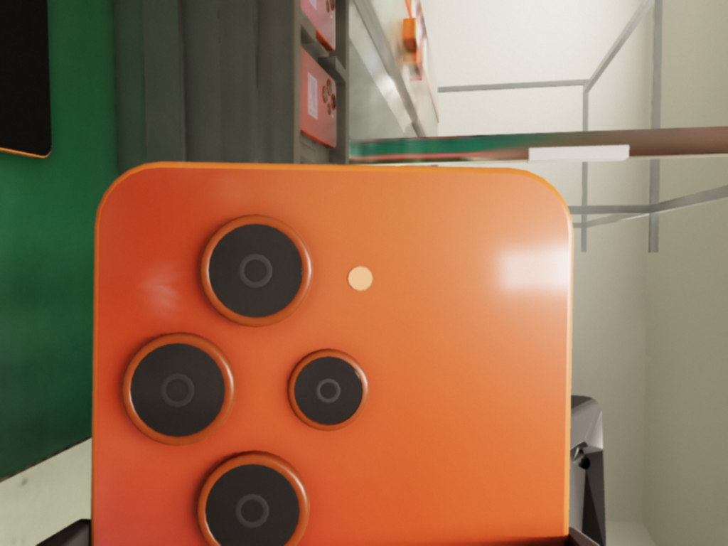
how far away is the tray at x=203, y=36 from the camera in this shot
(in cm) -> Roughly 50.2 centimeters.
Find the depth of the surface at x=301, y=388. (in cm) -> 9.3 centimeters.
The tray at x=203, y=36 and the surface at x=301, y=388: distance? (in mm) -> 482 millimeters or so.
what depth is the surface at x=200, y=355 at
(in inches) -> The surface at x=200, y=355 sits about 3.6 inches away.
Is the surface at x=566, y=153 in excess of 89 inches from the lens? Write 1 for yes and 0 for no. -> 0
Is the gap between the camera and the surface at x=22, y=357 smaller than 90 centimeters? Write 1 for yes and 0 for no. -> 1
